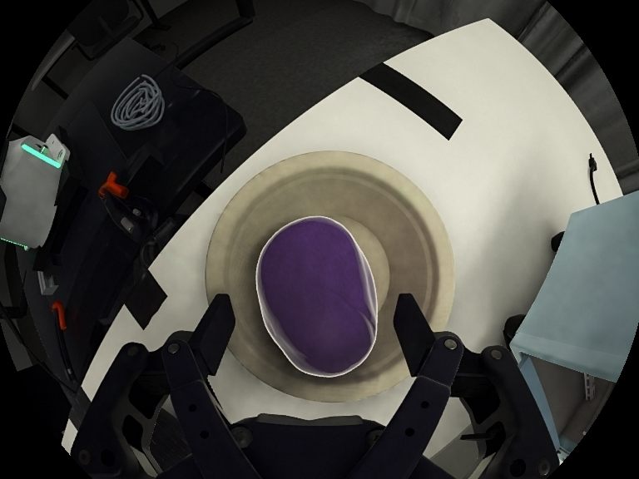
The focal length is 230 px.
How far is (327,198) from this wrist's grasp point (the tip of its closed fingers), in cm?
6.8

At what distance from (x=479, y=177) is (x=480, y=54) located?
10.46 inches

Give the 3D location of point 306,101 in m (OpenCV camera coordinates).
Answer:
(-0.071, -0.753, 1.086)

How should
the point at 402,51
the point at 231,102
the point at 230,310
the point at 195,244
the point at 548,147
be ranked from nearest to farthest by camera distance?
the point at 230,310 → the point at 195,244 → the point at 548,147 → the point at 231,102 → the point at 402,51

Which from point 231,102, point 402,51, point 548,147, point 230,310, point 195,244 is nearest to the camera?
point 230,310

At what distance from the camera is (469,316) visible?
0.514 feet

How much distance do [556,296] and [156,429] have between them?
0.393m

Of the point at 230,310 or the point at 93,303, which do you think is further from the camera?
the point at 93,303

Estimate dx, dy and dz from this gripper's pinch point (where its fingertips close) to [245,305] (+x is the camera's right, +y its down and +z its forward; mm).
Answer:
(-43, 10, 11)

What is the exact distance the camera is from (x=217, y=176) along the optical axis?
1.014 meters

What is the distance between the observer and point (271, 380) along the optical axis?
0.377 feet

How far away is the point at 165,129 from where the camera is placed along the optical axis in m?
0.227

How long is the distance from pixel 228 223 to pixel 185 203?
107.8 centimetres

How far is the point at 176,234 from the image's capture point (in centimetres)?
16.4

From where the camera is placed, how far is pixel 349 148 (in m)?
0.177

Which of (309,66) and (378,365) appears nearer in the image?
(378,365)

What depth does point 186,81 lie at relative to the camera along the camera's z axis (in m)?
0.240

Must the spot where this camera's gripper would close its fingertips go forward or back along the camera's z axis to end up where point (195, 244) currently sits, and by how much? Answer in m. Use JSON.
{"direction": "forward", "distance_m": 0.041}

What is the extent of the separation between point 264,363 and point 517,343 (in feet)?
0.617

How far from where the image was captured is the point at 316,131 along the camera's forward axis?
0.179 metres

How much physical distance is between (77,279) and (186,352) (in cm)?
32.1

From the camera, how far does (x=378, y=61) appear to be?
1.157m

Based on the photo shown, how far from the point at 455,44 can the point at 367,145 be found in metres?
0.282

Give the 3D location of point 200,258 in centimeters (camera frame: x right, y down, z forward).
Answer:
(-9.4, 1.5, 16.2)

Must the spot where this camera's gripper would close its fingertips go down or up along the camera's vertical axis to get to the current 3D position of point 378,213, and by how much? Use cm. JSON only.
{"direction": "up", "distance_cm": 4.9}

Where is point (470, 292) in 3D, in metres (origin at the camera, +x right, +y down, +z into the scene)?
(0.128, 0.045, 0.160)

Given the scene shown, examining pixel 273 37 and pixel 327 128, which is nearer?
pixel 327 128
